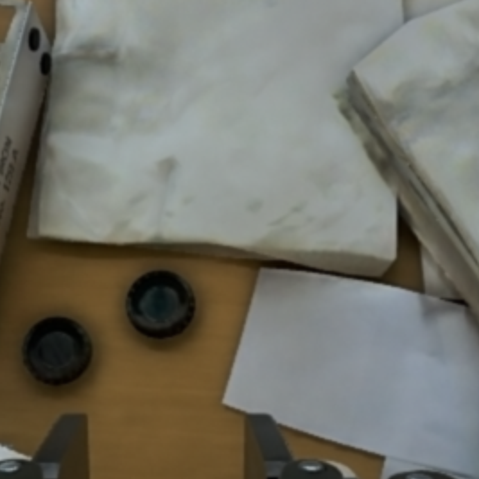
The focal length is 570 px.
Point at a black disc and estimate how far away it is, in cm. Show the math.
Pixel: (162, 302)
Endpoints: (126, 304), (195, 304)
Apparent span = 195 - 126 = 69 px
Physical span ≈ 3.2 cm
Depth = focal length × physical span / apparent span = 570 × 3.2 / 69 = 26.4 cm
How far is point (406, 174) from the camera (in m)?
0.256
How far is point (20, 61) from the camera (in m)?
0.244
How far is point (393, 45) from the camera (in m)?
0.256
